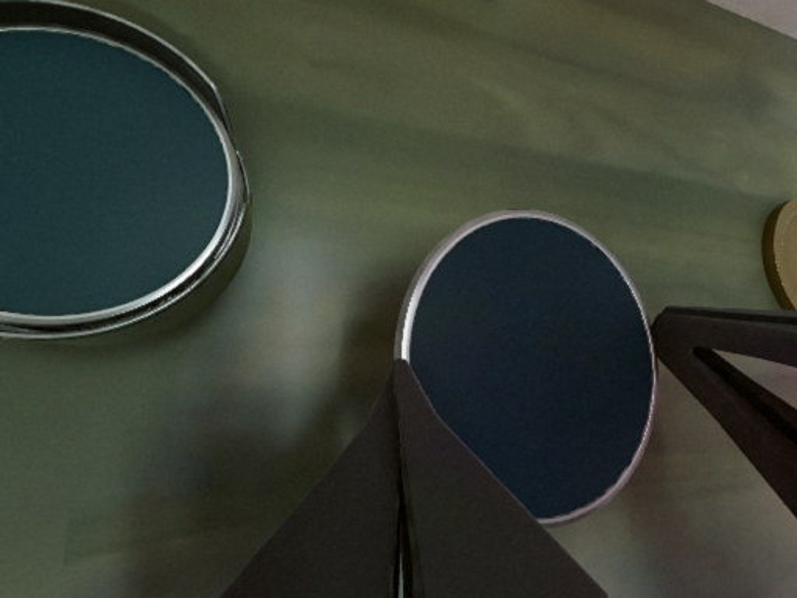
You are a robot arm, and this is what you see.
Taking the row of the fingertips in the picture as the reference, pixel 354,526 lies below it.
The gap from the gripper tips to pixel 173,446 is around 112 mm.
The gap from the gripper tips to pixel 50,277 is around 114 mm.
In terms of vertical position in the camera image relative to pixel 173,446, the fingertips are further up.
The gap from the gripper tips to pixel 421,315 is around 20 mm.
